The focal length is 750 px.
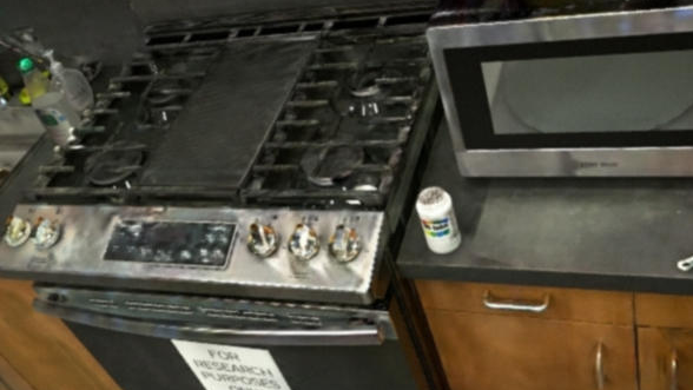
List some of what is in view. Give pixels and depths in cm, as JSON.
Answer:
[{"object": "stove grate", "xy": [64, 151], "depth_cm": 151.4}, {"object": "flat black slab", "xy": [248, 98], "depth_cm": 146.1}]

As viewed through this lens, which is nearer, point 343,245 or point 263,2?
point 343,245

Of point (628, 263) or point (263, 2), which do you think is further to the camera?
point (263, 2)

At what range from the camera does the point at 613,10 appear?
0.965 m

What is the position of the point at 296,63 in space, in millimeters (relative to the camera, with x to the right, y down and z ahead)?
(-101, -265, 1505)

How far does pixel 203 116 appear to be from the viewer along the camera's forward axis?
4.792 feet

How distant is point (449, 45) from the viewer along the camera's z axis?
106.6 cm

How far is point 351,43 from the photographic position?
5.019 ft

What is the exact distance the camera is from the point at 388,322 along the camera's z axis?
1.208 meters

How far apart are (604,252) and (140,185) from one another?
31.12 inches

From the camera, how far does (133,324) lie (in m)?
1.351

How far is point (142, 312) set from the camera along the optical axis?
1.428 m

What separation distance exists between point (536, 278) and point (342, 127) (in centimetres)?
49.3

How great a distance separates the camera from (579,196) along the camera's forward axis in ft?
3.854

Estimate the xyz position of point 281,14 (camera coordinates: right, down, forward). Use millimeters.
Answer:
(-144, -396, 1646)

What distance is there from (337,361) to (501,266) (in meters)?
0.388

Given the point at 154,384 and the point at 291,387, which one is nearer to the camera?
the point at 291,387

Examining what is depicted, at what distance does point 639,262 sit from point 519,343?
31.1 cm
